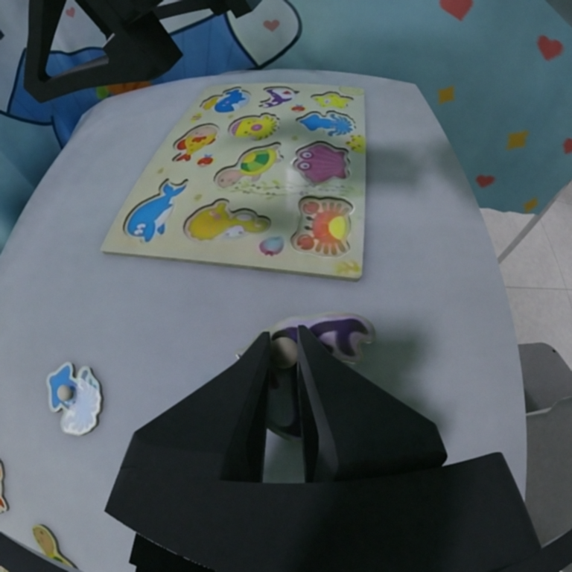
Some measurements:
Looking through the camera, the pale yellow puzzle board near (258, 185) is about 9.7 inches away.
In the depth comparison of pixel (386, 93) and pixel (190, 160), the closer one is pixel (190, 160).
Between pixel (150, 531) and pixel (27, 485), the object deeper in the scene is pixel (27, 485).
From where the picture was taken, pixel (336, 405) is about 2.1 inches away.
Pixel (190, 160) and the pale yellow puzzle board near (258, 185) sit about 3.4 inches from each other.
